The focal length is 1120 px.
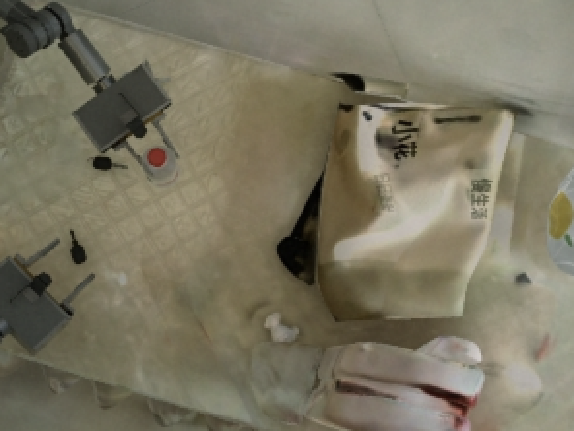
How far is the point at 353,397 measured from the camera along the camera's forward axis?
1.882m

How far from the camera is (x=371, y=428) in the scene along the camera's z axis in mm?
1843

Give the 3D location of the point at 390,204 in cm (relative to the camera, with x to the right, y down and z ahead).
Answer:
(19.0, -2.0, 204.6)

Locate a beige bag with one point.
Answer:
(431, 239)

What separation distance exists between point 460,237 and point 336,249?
22.8 centimetres

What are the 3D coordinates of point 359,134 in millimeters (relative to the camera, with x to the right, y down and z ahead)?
(136, -150, 2092)

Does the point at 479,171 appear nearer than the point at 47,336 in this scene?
No

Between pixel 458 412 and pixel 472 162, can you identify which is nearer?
pixel 458 412

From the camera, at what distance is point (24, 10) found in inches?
73.78

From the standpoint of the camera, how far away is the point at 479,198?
2.066m

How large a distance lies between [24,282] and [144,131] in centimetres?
32.7

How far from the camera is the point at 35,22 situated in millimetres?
1860

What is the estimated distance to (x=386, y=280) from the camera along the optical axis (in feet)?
6.569

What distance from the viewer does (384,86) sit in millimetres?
2159

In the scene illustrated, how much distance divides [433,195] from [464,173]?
0.072 metres

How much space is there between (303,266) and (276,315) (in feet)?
0.344

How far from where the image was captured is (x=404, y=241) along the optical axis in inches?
79.91
